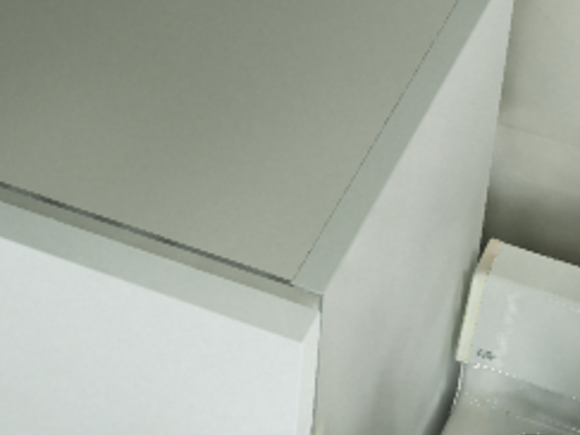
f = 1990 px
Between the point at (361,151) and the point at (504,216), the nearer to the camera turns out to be the point at (361,151).
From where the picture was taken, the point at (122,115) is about 2.3 m away.
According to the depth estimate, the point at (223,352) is 2.2 m from the camera.
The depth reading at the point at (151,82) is 2.4 m.
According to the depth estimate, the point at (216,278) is 2.1 m from the camera.
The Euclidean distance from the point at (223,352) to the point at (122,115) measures 0.3 m.
